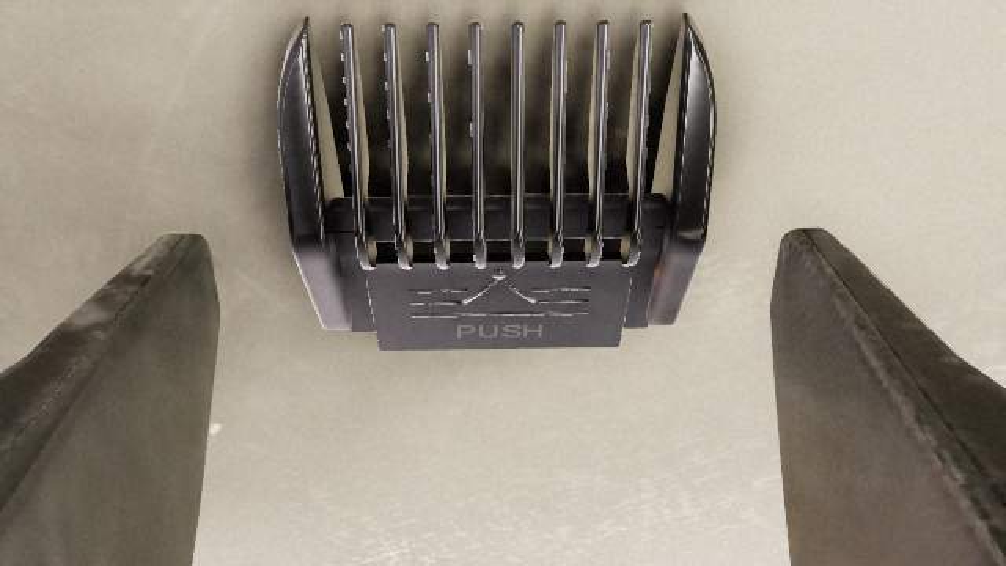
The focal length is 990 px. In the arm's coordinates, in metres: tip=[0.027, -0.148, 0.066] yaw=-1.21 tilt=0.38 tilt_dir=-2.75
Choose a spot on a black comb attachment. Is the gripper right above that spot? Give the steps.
Black comb attachment: at (404, 293)
Going straight down, the gripper lands at: (493, 279)
Offset right in the image ≈ -0.011 m
Offset up in the image ≈ -0.002 m
Image right, in the arm's axes = (cos(yaw), sin(yaw)) = (cos(-1.21), sin(-1.21)) = (0.353, -0.936)
Image up, in the arm's axes = (-sin(yaw), cos(yaw)) = (0.936, 0.353)
Move = offset right × image right + offset up × image up = -0.011 × (0.353, -0.936) + (-0.002) × (0.936, 0.353) = (-0.006, 0.010) m
Goal = tip + move = (0.027, -0.148) + (-0.006, 0.010) = (0.021, -0.138) m
Length of the move = √((-0.006)² + 0.010²) = 0.012 m
Lined up (within 0.02 m)? 0.012 < 0.02, so yes
